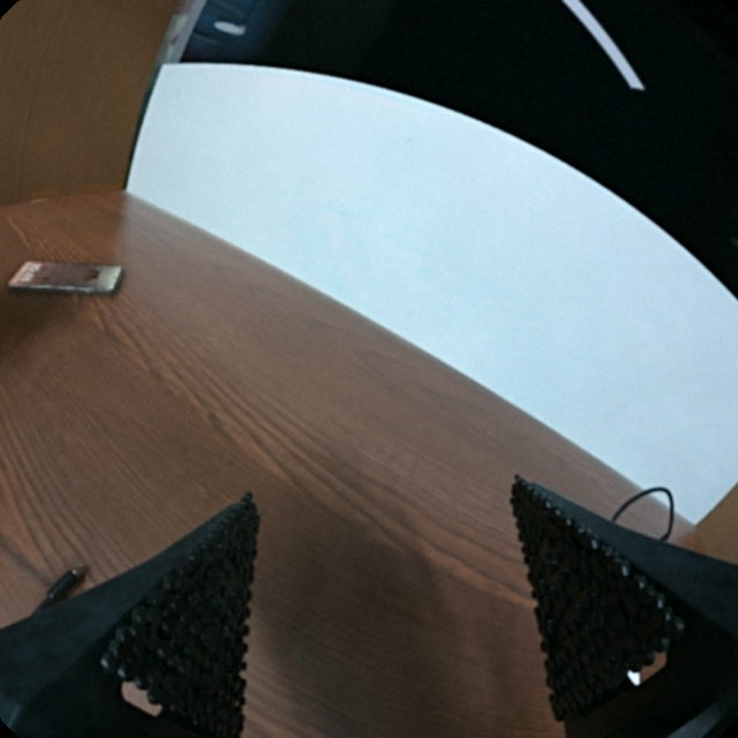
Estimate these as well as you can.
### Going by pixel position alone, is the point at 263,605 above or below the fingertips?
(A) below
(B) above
(A)

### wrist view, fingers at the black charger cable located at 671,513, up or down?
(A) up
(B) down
(B)

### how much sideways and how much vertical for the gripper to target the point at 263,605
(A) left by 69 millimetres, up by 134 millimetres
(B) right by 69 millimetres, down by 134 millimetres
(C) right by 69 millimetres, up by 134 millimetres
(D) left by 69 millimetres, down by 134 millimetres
(D)

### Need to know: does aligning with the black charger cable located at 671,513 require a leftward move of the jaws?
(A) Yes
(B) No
(B)

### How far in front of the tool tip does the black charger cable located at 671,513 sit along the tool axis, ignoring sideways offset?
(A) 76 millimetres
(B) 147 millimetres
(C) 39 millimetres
(A)

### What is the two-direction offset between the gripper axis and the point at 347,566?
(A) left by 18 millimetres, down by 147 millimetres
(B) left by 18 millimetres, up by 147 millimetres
(A)

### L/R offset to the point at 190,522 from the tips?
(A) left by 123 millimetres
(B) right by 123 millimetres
(A)

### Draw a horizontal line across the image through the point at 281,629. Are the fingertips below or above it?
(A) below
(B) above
(B)

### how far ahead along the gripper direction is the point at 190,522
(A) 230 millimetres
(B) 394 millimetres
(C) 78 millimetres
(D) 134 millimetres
(C)

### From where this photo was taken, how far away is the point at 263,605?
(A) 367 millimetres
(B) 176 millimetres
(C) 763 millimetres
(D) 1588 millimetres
(B)

